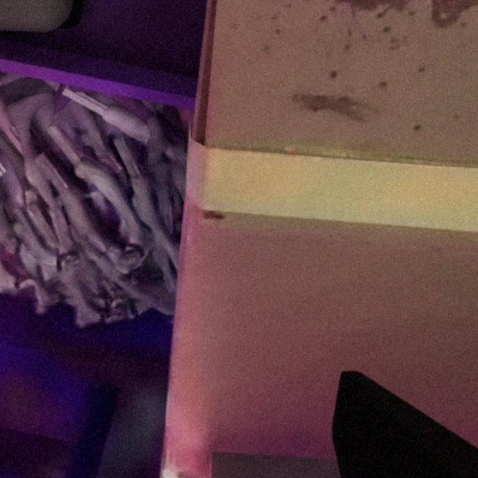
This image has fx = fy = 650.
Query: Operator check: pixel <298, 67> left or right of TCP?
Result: right
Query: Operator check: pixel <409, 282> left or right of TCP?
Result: right
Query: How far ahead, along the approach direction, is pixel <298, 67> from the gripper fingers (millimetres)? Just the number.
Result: 125
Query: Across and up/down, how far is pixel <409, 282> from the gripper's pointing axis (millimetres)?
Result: right by 106; down by 60
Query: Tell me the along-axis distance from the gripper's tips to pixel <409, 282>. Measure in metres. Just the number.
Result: 0.131
